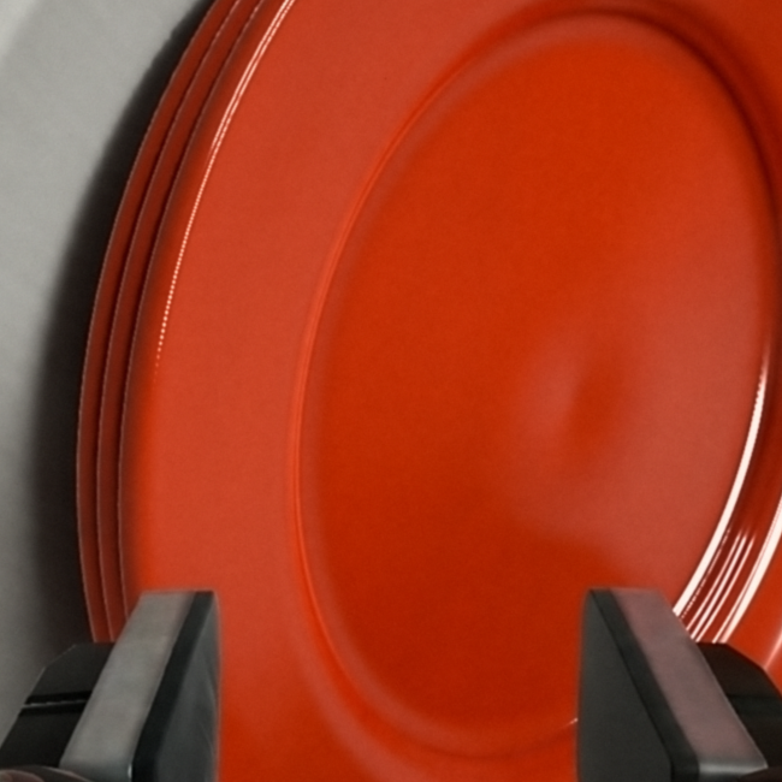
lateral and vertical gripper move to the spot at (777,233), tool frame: Right by 0.104 m / up by 0.019 m
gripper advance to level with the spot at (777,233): 0.238 m
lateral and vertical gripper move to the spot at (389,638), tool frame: Right by 0.002 m / down by 0.057 m
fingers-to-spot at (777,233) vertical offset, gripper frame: Up by 0.019 m
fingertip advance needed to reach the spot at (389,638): 0.149 m
